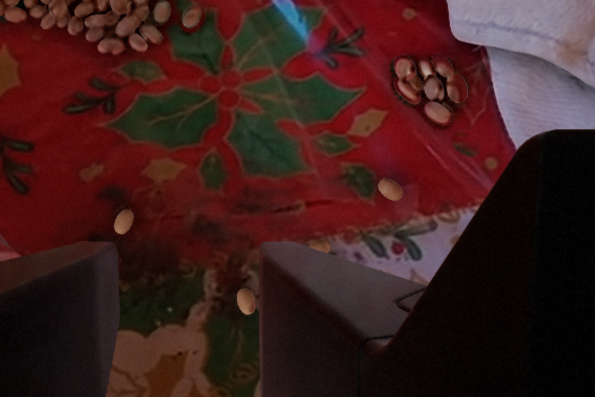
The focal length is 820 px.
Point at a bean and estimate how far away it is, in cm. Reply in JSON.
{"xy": [433, 110], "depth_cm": 30.6}
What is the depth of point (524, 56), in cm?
31.4
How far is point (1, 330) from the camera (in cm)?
6.1
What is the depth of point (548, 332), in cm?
2.7
